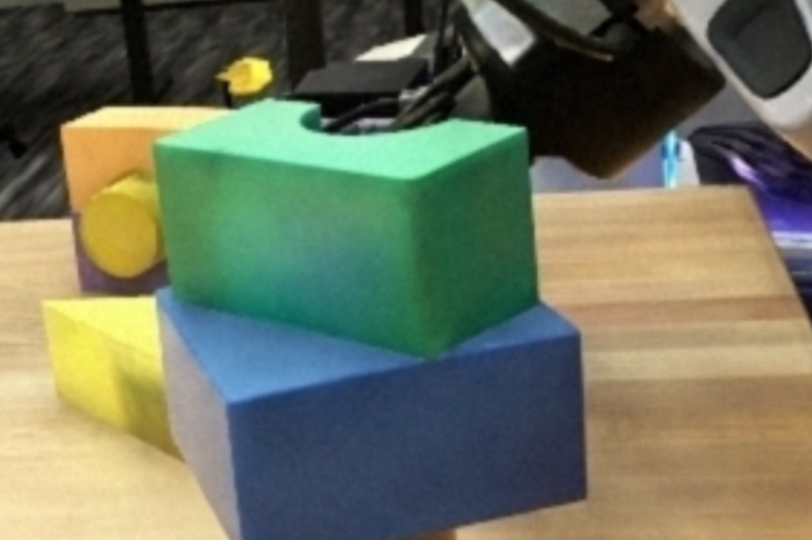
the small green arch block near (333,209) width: 4.2 centimeters
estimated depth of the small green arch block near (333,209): 33.5 centimeters
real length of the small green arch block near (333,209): 8.3 centimeters
